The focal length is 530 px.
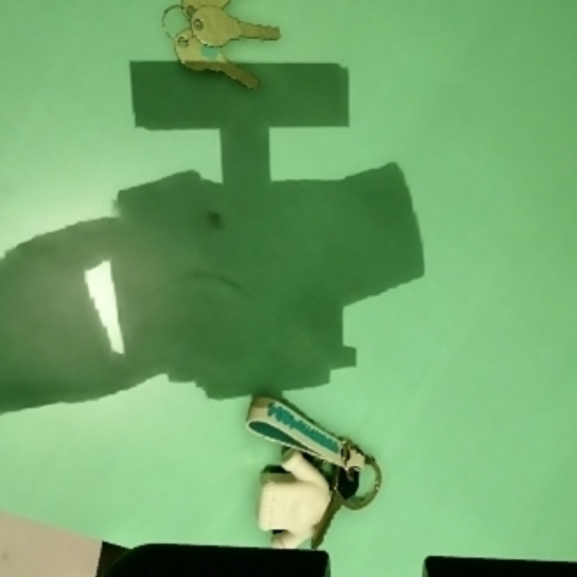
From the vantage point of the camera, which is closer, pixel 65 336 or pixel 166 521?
pixel 65 336

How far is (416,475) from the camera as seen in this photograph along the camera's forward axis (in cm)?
33.2

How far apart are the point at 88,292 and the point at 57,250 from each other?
0.080ft

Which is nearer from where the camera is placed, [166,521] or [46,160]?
[46,160]

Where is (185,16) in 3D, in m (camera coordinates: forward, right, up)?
(0.265, -0.048, 0.130)

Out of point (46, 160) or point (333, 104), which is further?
point (333, 104)

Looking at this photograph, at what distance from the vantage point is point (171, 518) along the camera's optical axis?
30.0cm

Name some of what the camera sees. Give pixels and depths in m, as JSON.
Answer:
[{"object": "keys", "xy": [196, 48], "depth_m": 0.267}]

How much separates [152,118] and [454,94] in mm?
168

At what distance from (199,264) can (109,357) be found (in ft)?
0.21

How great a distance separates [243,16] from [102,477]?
247 mm

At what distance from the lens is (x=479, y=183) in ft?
1.03

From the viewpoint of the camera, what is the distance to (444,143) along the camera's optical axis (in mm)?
305

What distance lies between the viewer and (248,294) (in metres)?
0.29

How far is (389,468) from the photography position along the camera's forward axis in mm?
327

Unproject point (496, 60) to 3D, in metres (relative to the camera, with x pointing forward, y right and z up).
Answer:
(0.305, 0.123, 0.134)

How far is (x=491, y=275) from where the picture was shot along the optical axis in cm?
32.4

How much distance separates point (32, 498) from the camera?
0.926 ft
